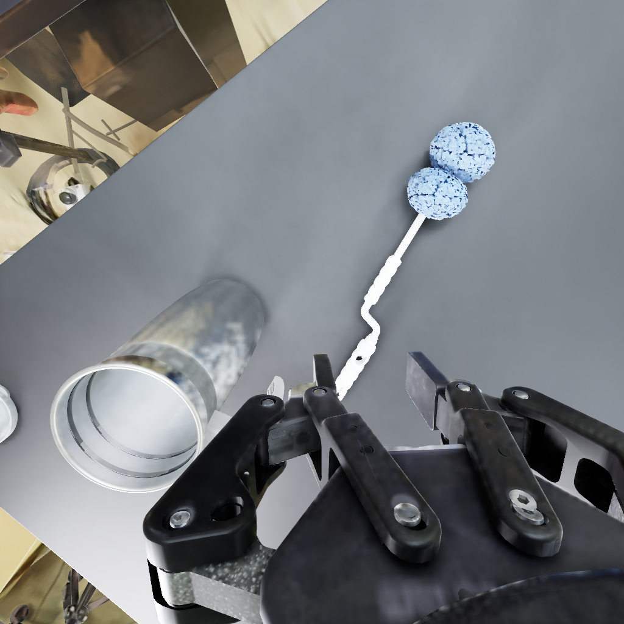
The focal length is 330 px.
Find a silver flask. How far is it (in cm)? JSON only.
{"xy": [203, 342], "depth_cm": 22.6}
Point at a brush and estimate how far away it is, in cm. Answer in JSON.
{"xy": [452, 165], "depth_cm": 30.6}
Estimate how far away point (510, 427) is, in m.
0.116
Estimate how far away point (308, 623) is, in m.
0.053
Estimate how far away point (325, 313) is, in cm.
40.1
